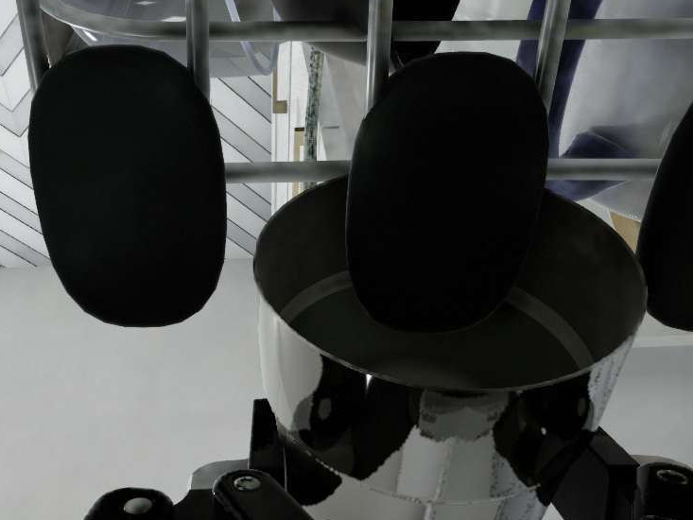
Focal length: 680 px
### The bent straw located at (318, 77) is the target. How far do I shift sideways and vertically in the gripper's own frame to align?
left by 0.1 inches; up by 3.9 inches

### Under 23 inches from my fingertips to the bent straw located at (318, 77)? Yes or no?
yes

